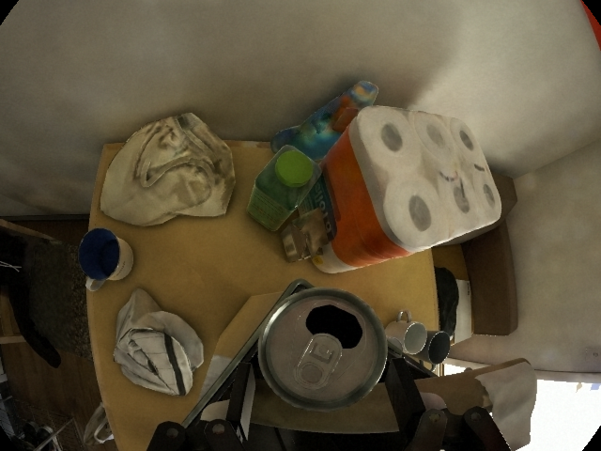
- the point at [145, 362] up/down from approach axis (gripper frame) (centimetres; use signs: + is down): 22.0
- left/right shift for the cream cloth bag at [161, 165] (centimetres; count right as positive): -27.0
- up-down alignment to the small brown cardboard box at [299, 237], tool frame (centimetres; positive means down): 2.6
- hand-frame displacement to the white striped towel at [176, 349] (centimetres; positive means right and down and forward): [-23.3, 20.4, 19.4]
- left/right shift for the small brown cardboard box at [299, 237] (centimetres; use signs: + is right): -1.4
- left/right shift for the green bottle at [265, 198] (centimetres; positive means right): -7.0
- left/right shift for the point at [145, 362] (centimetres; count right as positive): -29.2
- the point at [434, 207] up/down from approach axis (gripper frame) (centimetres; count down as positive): -5.0
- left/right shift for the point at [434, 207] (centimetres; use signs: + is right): 17.0
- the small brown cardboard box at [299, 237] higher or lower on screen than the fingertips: higher
